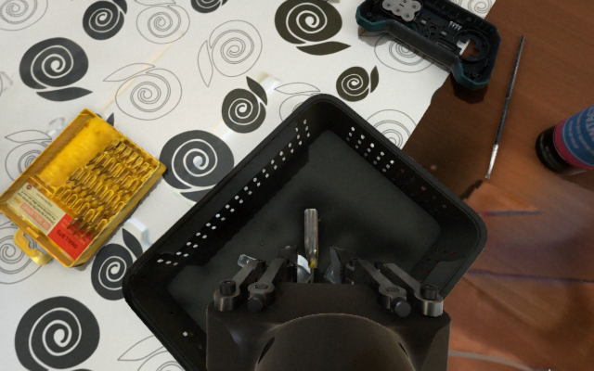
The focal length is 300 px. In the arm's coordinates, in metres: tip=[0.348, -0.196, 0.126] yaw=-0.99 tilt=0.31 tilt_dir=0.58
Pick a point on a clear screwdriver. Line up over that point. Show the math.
Clear screwdriver: pixel (308, 221)
Spot straight below the gripper: (311, 249)
Error right in the image ≈ -0.002 m
Error up in the image ≈ 0.025 m
Image right, in the arm's axes = (cos(yaw), sin(yaw)) = (cos(-0.99), sin(-0.99)) = (0.549, -0.836)
Image up, in the arm's axes = (-sin(yaw), cos(yaw)) = (0.836, 0.549)
Move = error right × image right + error up × image up = -0.002 × (0.549, -0.836) + 0.025 × (0.836, 0.549) = (0.020, 0.015) m
Goal = tip + move = (0.348, -0.196) + (0.020, 0.015) = (0.368, -0.181) m
Distance to move = √(0.020² + 0.015²) = 0.025 m
Lined up to begin with (within 0.02 m)? 0.025 ≥ 0.02, so no
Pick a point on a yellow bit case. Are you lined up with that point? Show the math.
Yellow bit case: pixel (60, 203)
Spot straight below the gripper: (311, 249)
Error right in the image ≈ -0.250 m
Error up in the image ≈ 0.041 m
Image right, in the arm's axes = (cos(yaw), sin(yaw)) = (cos(-0.99), sin(-0.99)) = (0.549, -0.836)
Image up, in the arm's axes = (-sin(yaw), cos(yaw)) = (0.836, 0.549)
Move = error right × image right + error up × image up = -0.250 × (0.549, -0.836) + 0.041 × (0.836, 0.549) = (-0.103, 0.232) m
Goal = tip + move = (0.348, -0.196) + (-0.103, 0.232) = (0.245, 0.036) m
Distance to move = √((-0.103)² + 0.232²) = 0.254 m
Lined up (within 0.02 m)? 0.254 ≥ 0.02, so no
